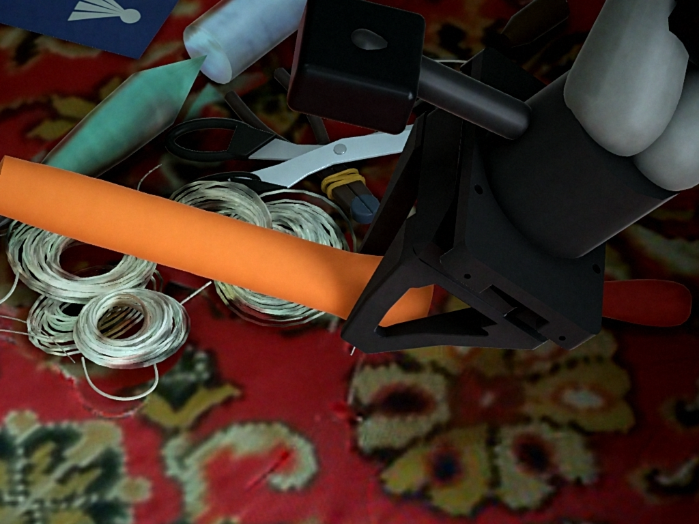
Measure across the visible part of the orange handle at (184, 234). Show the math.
Real size ≈ 2.4 cm
Edge pixels: (175, 268), (192, 206)
Size in pixels = √((192 − 175)² + (268 − 206)²) = 64 px
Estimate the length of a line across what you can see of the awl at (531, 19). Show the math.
Real size ≈ 1.5 cm
Edge pixels: (523, 7), (542, 35)
Size in pixels = √((542 − 523)² + (35 − 7)²) = 34 px
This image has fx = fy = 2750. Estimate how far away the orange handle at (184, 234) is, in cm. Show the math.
Depth = focal length × real size ÷ size in pixels = 2750 × 2.4 ÷ 64 = 103.1 cm
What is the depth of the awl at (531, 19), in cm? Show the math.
Depth = focal length × real size ÷ size in pixels = 2750 × 1.5 ÷ 34 = 121.3 cm
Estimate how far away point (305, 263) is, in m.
1.018
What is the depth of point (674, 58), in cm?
92.5
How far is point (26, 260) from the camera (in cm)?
116.3
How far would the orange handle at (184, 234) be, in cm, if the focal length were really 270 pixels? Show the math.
Depth = focal length × real size ÷ size in pixels = 270 × 2.4 ÷ 64 = 10.1 cm
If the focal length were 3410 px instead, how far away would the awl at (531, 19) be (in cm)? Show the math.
Depth = focal length × real size ÷ size in pixels = 3410 × 1.5 ÷ 34 = 150.4 cm
